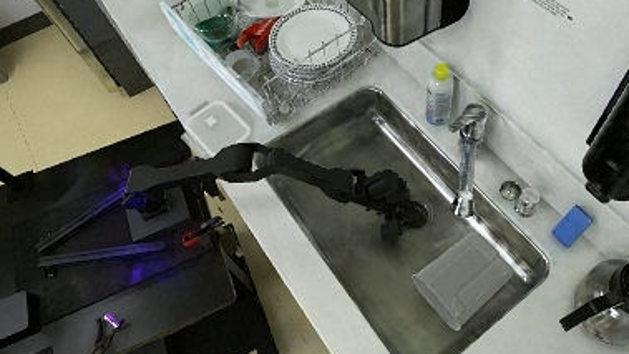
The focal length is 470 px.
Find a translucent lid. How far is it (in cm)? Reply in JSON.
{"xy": [226, 123], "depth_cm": 131.4}
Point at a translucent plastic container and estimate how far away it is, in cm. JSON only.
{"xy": [465, 276], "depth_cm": 112.5}
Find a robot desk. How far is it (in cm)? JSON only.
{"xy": [203, 306], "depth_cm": 110.0}
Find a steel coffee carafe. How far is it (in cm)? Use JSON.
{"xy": [623, 290], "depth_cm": 86.5}
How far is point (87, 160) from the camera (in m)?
1.327
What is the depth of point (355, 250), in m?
1.262
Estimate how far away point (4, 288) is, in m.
1.140
